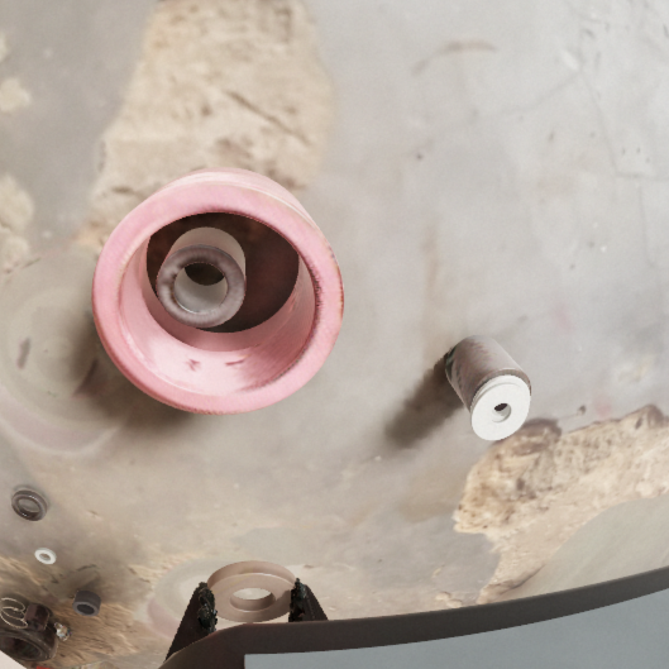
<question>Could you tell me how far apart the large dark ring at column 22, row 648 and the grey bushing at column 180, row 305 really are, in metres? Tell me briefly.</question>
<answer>~0.320 metres</answer>
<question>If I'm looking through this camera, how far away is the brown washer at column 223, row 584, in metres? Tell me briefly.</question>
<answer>The brown washer at column 223, row 584 sits about 0.101 metres away.</answer>
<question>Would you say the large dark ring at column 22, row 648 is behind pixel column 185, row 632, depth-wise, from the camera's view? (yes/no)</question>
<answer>Yes.</answer>
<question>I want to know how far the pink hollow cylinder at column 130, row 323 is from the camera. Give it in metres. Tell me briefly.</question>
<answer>I'd say 0.131 metres.</answer>
